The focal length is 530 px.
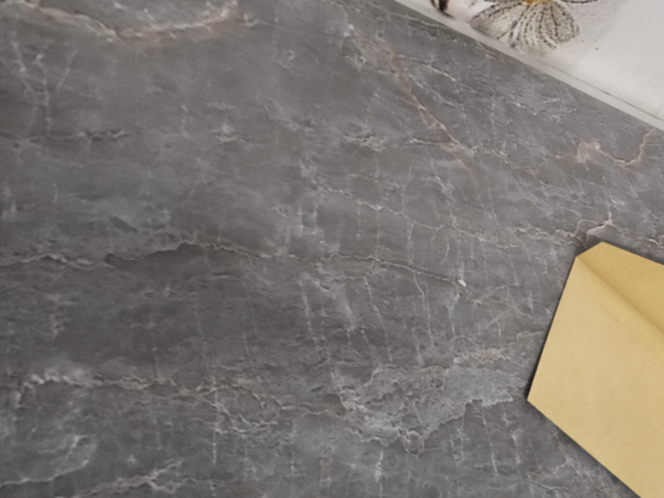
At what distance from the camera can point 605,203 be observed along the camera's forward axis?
375mm

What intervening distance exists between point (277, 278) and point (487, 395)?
12.1cm

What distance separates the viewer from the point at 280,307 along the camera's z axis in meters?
0.24

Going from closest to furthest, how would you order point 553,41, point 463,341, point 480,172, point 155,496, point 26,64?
point 155,496 < point 26,64 < point 463,341 < point 480,172 < point 553,41

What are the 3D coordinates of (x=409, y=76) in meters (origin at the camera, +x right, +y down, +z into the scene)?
(0.049, -0.110, 0.341)

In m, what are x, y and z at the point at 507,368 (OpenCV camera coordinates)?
(0.092, 0.062, 0.280)

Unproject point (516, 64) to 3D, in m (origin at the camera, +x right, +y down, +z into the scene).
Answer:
(0.137, -0.136, 0.399)

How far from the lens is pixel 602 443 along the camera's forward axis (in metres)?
0.28

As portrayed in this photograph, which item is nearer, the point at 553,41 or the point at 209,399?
the point at 209,399

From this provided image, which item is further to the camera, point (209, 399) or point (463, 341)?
point (463, 341)

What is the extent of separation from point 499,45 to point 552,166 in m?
0.12

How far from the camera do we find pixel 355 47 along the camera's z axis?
330 mm

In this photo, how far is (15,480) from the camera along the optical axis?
0.567 feet

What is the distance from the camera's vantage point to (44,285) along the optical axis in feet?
0.66

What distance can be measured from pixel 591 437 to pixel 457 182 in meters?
0.16

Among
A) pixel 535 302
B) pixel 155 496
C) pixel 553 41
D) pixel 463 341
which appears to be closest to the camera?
pixel 155 496

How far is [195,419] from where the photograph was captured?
20.4 cm

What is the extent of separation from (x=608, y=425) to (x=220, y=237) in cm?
22.9

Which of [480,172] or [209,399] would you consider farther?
[480,172]

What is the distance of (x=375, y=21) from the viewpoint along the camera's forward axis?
34.8 cm

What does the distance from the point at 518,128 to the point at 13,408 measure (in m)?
0.33

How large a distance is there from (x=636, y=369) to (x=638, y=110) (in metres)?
0.27

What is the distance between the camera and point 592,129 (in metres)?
0.41
